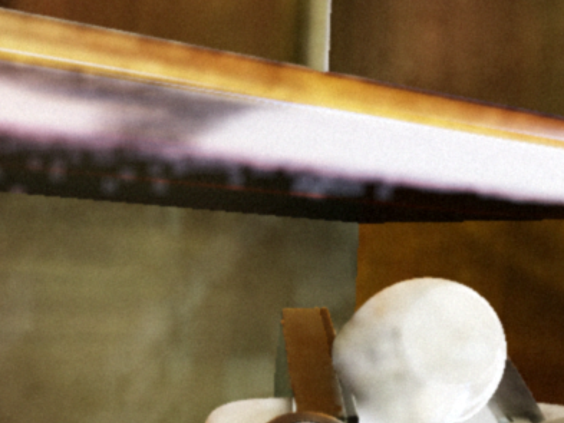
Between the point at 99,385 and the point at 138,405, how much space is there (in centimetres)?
2.1

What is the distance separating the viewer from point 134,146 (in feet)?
0.78

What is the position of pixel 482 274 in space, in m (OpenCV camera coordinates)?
(0.084, 0.027, 0.459)

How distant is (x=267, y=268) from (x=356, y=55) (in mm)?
162

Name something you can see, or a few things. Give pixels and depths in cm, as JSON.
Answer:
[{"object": "white rounded knob", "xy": [416, 385], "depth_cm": 12.5}]

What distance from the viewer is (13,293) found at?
40.4cm

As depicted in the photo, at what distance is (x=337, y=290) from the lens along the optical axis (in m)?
0.51

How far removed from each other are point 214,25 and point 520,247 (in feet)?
0.91

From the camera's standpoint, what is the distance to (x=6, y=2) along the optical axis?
267 millimetres

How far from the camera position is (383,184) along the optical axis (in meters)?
0.31

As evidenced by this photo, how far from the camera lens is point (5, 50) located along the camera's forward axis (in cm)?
14.2

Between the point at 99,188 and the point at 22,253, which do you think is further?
the point at 22,253

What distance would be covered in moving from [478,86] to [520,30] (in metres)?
0.02

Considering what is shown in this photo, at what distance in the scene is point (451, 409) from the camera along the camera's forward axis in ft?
0.42

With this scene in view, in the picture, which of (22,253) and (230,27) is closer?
(230,27)

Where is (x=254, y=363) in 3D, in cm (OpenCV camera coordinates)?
(-1.2, 6.8, 47.8)

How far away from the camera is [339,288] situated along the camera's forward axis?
51.0 cm
